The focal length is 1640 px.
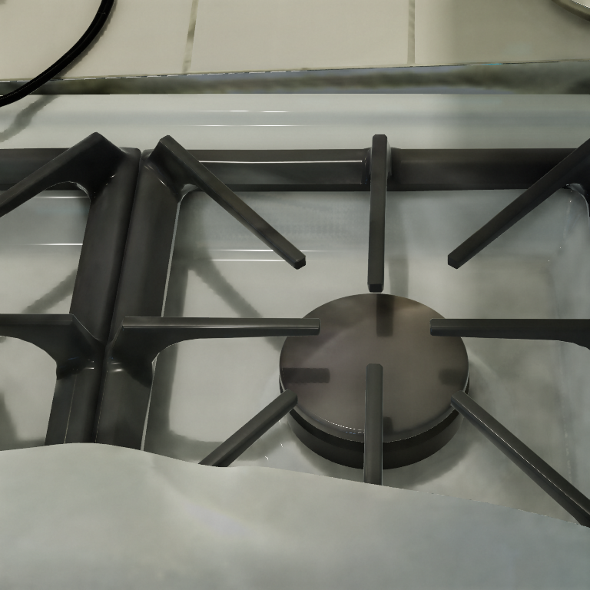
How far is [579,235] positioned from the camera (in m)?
0.75

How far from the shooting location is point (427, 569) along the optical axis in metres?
0.58

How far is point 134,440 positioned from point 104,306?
0.07 m

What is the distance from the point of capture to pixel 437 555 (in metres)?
0.58

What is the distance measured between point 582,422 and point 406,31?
0.23 meters

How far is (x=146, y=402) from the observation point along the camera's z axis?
2.215ft

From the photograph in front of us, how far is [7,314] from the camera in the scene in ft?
2.22

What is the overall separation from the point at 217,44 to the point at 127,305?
17.6cm

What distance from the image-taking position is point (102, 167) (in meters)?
0.76

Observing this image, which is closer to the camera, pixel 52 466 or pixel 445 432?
pixel 52 466

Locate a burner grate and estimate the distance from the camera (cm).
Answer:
(111, 173), 76.5 cm

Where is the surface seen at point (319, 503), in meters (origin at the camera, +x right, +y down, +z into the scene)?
(0.009, 0.075, 0.590)

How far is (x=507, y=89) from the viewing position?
80.5cm

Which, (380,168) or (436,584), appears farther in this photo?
(380,168)

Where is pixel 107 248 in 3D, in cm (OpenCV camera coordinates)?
(-8.3, -2.1, 73.2)

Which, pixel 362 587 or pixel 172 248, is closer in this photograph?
pixel 362 587

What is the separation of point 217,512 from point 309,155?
0.741 feet

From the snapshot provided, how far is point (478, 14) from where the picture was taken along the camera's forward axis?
2.690ft
